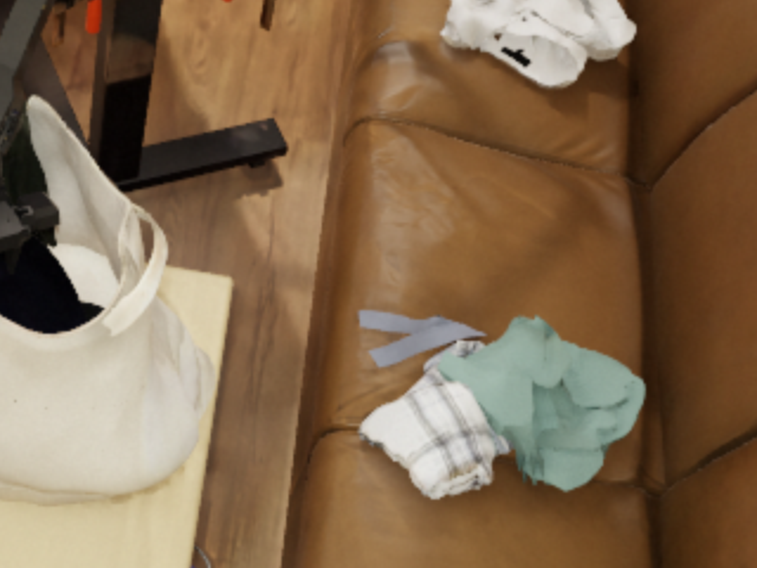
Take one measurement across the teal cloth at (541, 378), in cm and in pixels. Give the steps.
Physical size ≈ 23.6 cm
Endpoints: (506, 333), (604, 459)
Apparent size = √((604 - 506)² + (459 - 333)²) = 160 px
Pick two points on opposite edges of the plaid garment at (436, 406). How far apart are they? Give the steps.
Physical size ≈ 27.6 cm
Endpoints: (436, 317), (436, 499)
Apparent size = 499 - 317 = 182 px
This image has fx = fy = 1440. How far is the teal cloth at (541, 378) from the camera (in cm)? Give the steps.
Depth = focal length · physical size / apparent size = 1440 · 23.6 / 160 = 212.4 cm
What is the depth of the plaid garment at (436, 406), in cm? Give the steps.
Depth = focal length · physical size / apparent size = 1440 · 27.6 / 182 = 218.4 cm
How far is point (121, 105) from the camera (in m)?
2.530
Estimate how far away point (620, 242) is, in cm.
241.2
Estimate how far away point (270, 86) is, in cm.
304.0
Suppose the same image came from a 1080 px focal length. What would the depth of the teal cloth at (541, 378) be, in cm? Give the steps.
Depth = focal length · physical size / apparent size = 1080 · 23.6 / 160 = 159.3 cm
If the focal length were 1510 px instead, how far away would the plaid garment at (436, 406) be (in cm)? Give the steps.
Depth = focal length · physical size / apparent size = 1510 · 27.6 / 182 = 229.0 cm
